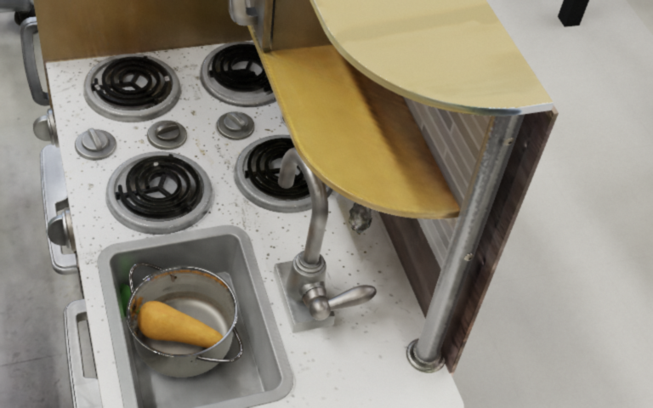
> What depth does the camera see the tap lever seen at (320,309) at (m)? No need to be exact. Format: JSON
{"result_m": 1.02}
> Estimate the distance between the camera and the grey door handle seen at (31,69). In m, please. No need to be exact. Format: JSON
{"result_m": 1.37}
> How much more distant from the viewpoint is the point at (248,35) than the point at (326,373) (m)? No need to be exact. Format: JSON
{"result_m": 0.36}
> For the log: distance between the tap lever seen at (320,309) and the grey door handle seen at (31,69) (m)? No need to be exact. Format: JSON
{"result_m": 0.64}
